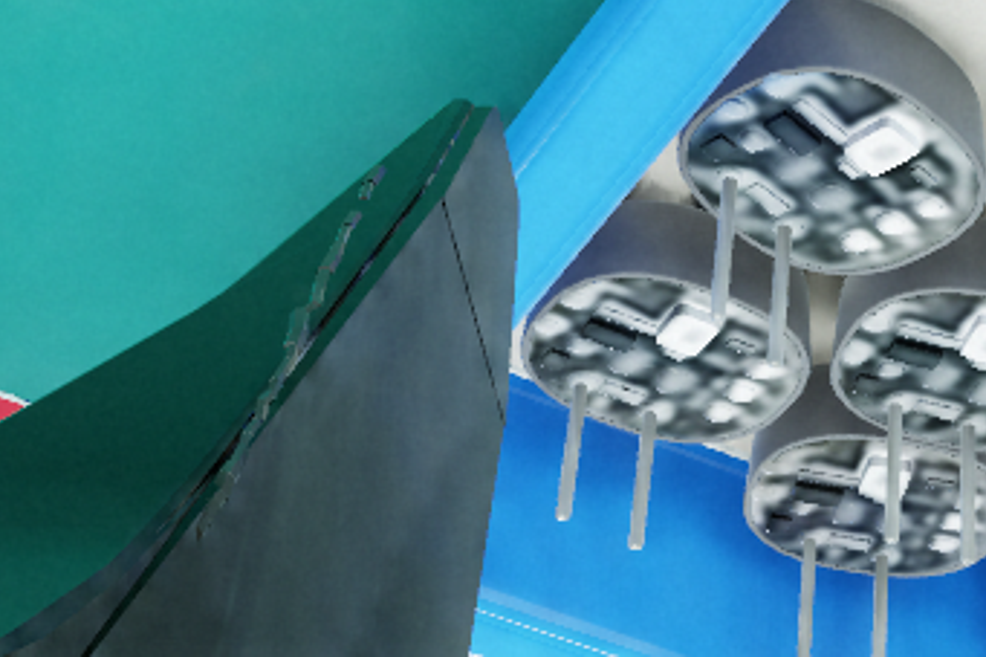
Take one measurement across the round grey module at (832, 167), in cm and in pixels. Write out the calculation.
Physical span ~ 3.2 cm
Endpoints: (711, 314), (937, 43)
Apparent span = sqrt((937 - 711)**2 + (314 - 43)**2) = 353 px
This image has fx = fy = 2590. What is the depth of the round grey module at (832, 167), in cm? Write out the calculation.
Depth = focal length * physical span / apparent span = 2590 * 3.2 / 353 = 23.5 cm
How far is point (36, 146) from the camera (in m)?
0.25
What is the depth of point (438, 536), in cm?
13.2
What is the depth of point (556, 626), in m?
0.26
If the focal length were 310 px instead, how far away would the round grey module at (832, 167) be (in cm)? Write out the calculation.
Depth = focal length * physical span / apparent span = 310 * 3.2 / 353 = 2.8 cm
